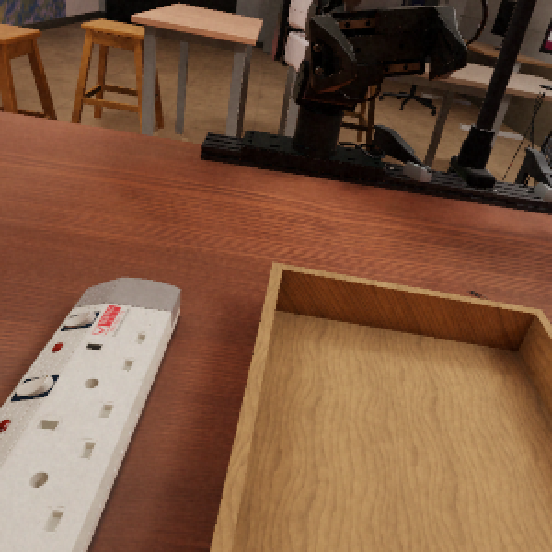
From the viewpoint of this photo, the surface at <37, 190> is 49 cm away.
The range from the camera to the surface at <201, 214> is 50 cm.
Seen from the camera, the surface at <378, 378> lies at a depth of 33 cm.
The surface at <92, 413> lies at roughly 26 cm from the camera.
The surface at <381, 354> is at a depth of 35 cm.
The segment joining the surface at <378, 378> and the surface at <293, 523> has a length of 12 cm.
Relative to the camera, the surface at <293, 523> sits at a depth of 25 cm.
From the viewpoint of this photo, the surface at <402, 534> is 25 cm away.
